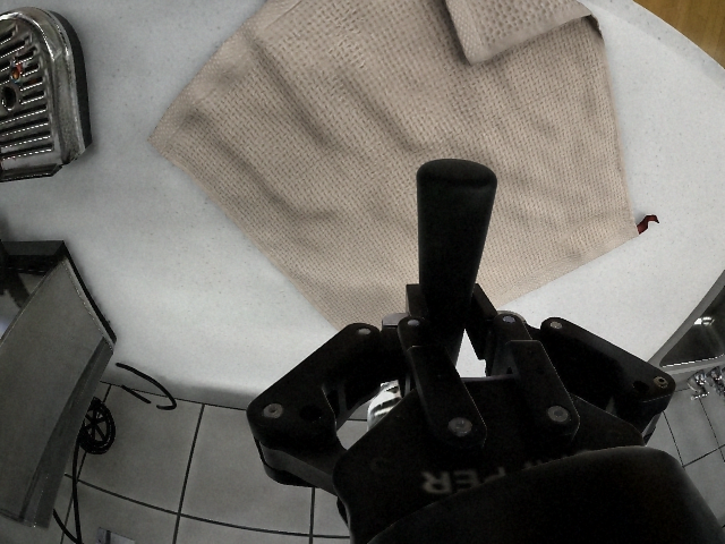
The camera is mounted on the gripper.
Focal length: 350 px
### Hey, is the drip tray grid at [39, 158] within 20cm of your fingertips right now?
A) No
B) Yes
A

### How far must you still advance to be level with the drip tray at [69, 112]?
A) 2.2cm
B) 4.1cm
B

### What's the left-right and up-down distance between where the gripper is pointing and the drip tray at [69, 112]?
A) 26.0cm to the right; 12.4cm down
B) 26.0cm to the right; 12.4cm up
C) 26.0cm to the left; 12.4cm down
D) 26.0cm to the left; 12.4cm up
D

